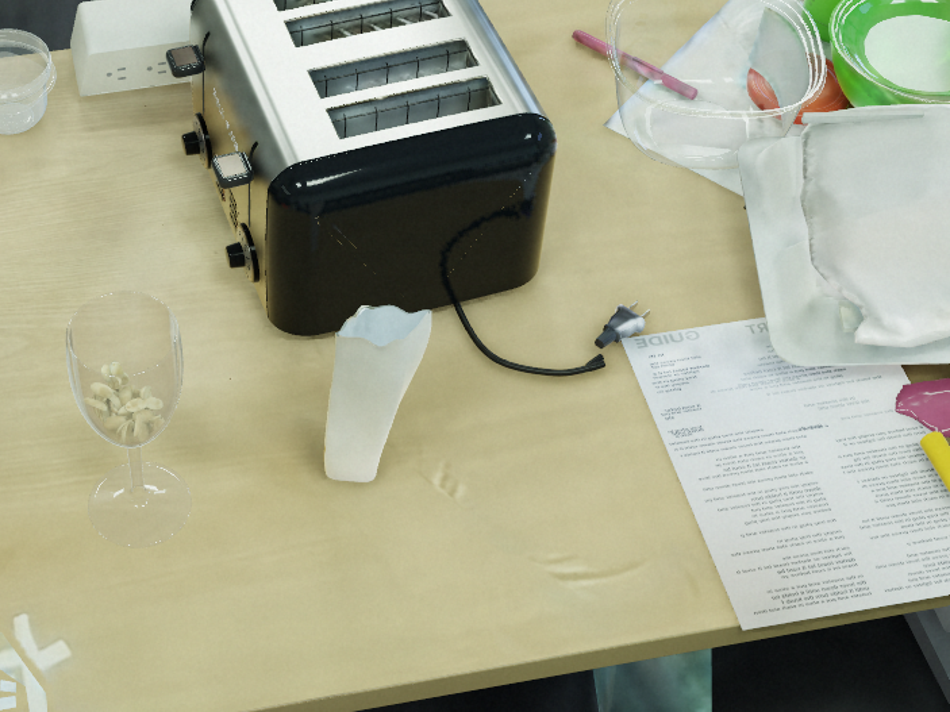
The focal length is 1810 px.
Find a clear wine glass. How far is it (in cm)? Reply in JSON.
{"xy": [119, 320], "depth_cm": 129.7}
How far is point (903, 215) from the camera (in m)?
1.446
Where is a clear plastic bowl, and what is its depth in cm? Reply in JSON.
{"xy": [16, 92], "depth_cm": 162.7}
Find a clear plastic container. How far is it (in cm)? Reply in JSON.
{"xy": [700, 43], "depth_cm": 170.5}
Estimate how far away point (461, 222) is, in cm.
144.9
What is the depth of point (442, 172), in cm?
140.9
